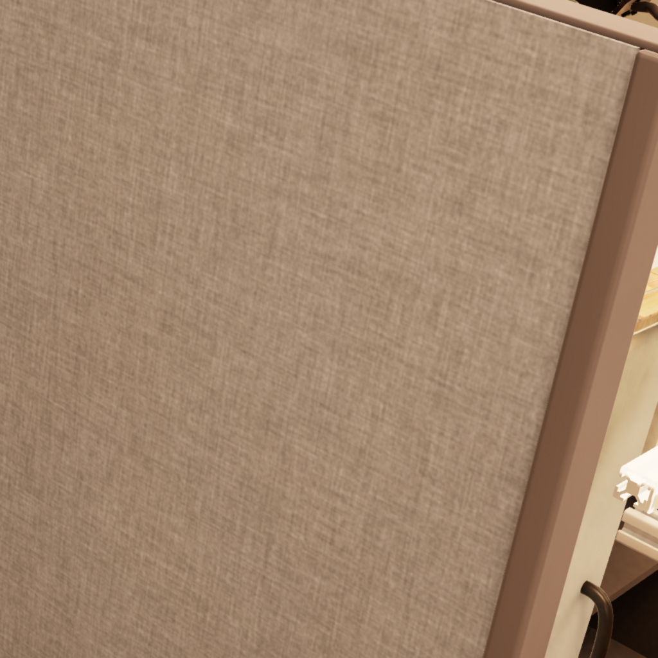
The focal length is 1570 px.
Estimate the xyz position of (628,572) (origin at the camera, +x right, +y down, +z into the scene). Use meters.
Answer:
(0.278, 0.226, 1.463)

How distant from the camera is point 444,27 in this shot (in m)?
0.740

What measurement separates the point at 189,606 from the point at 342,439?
0.576ft

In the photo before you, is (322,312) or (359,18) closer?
(359,18)

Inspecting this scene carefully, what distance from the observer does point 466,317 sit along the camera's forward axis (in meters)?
0.774

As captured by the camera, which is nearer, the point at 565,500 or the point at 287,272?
the point at 565,500

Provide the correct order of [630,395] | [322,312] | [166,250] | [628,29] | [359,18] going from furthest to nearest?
[630,395] → [166,250] → [322,312] → [359,18] → [628,29]

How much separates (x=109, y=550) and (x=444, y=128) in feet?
1.229

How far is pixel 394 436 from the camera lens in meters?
0.820

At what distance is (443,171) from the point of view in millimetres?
761

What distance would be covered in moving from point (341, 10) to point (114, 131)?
0.175 m

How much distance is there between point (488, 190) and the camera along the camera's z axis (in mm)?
748

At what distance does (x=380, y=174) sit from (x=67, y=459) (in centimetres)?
31.4

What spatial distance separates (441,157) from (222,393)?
0.681ft

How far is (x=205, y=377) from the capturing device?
2.918 ft

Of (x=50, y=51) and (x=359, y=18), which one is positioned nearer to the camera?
(x=359, y=18)

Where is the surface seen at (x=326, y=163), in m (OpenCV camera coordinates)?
(-0.001, -0.084, 0.801)

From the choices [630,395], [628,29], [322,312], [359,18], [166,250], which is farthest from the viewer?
[630,395]

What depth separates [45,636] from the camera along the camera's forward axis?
1.035m

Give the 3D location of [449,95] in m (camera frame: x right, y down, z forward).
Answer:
(0.057, -0.111, 0.748)

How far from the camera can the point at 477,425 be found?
0.787m

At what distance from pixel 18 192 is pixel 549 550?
38.8 centimetres

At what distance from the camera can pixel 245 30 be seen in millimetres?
811
